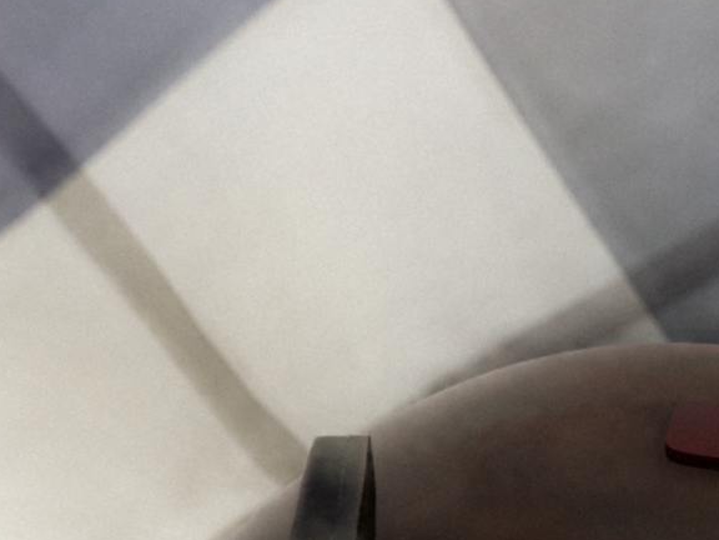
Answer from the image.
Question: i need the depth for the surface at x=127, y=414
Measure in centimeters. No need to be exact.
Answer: approximately 25 cm

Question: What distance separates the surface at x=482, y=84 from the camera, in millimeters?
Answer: approximately 222 mm

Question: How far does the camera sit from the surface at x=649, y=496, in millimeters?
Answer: approximately 157 mm

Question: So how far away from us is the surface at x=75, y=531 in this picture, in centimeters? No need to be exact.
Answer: approximately 26 cm

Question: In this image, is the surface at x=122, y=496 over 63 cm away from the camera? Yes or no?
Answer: no

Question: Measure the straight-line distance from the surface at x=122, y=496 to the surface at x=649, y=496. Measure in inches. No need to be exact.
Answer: approximately 5 in

